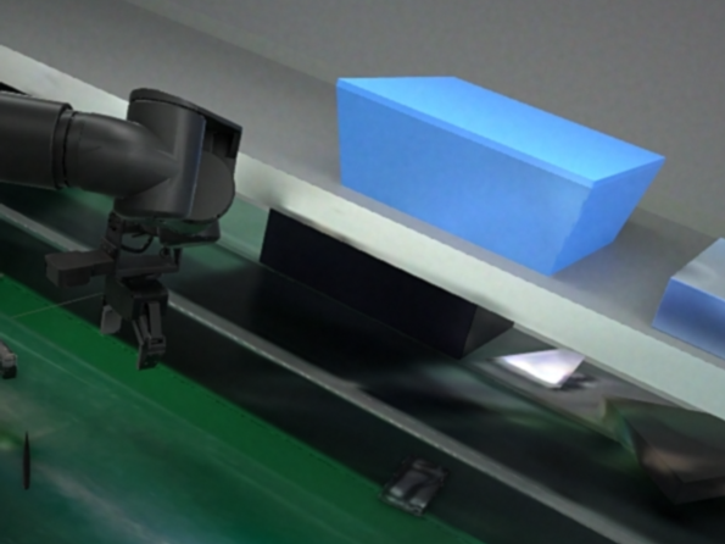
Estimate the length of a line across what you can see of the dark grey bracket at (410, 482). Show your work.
Real span ≈ 8.1 cm
Edge pixels: (394, 472), (434, 498)
Span in the image = sqrt((434 - 394)^2 + (498 - 472)^2) = 48 px
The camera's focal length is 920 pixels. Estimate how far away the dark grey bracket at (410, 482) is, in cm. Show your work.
Distance = focal length * real span / span in the image = 920 * 8.1 / 48 = 155.2 cm
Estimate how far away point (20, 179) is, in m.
0.871
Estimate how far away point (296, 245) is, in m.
2.075
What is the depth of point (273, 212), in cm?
208.1
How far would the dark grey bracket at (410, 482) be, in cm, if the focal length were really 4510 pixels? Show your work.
Distance = focal length * real span / span in the image = 4510 * 8.1 / 48 = 761.1 cm
